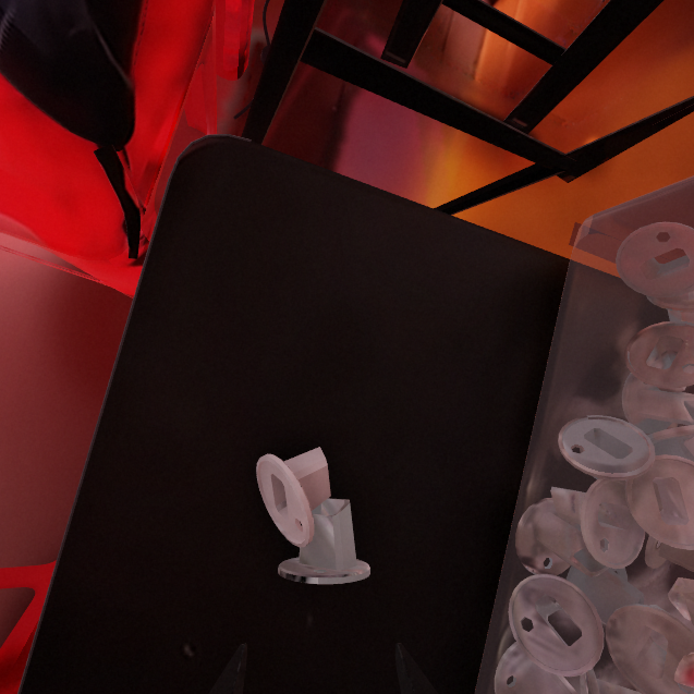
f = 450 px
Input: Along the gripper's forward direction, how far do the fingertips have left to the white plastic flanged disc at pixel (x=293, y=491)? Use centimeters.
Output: About 1.6 centimeters.
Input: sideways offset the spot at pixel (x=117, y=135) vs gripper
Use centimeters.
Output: Roughly 18.0 centimeters to the left.
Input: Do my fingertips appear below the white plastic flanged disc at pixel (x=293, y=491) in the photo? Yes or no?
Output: Yes.
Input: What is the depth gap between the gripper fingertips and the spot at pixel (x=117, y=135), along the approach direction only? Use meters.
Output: 0.275 meters more.
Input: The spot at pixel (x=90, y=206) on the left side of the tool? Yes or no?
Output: yes
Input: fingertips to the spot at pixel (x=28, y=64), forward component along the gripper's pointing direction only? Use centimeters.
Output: About 22.9 centimeters, forward only.
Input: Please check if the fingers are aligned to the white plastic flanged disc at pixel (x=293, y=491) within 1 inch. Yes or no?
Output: no
